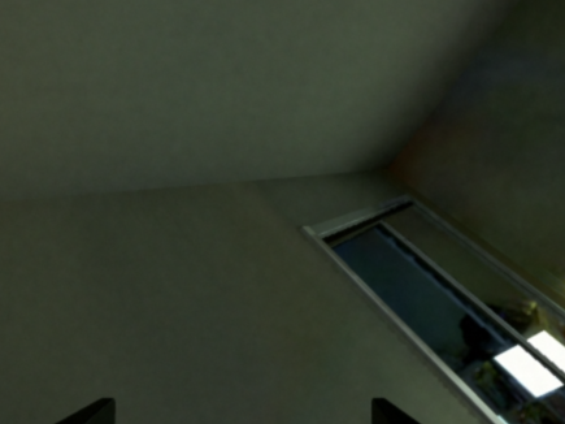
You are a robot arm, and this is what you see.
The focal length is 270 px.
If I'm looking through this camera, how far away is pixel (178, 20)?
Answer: 69.1 cm
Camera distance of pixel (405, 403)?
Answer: 83.5 cm
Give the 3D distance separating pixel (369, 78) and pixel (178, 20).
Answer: 113.9 cm
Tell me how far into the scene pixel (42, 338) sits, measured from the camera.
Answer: 53.4 cm
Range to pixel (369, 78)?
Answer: 151.5 cm
